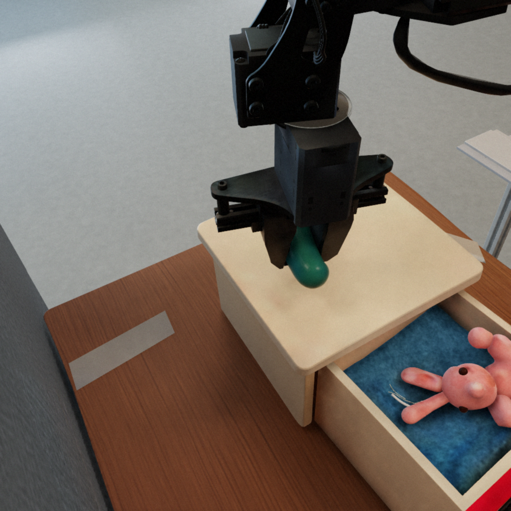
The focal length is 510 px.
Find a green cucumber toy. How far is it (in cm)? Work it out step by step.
Position in the image: (298, 257)
Endpoints: (288, 266), (318, 251)
Size in the image = sqrt((318 - 288)^2 + (266 - 251)^2) = 34 px
Actual size ≈ 2.0 cm
Distance from the camera = focal length * actual size / size in the image = 510 * 2.0 / 34 = 30.0 cm
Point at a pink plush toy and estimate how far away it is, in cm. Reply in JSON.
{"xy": [463, 391], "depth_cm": 30.4}
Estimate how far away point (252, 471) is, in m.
0.36
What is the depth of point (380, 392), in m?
0.33
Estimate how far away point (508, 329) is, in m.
0.33
